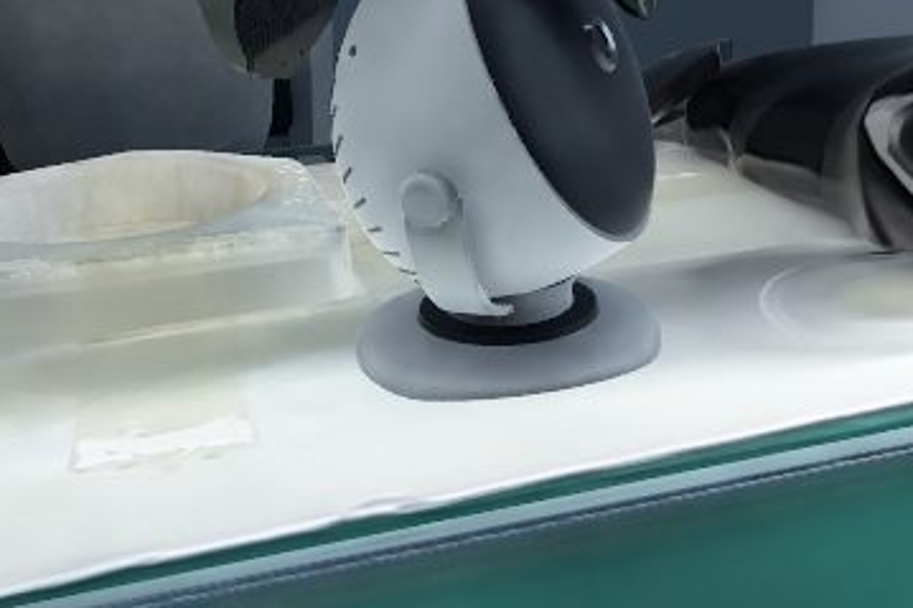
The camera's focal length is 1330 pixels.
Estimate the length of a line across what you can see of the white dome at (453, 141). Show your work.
Actual size ~ 9.6 cm
Endpoints: (333, 155), (650, 119)
Size in the image = sqrt((650 - 333)**2 + (155 - 119)**2) = 319 px
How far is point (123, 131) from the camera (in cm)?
71.9
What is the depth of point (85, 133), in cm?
71.4
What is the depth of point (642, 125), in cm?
40.4
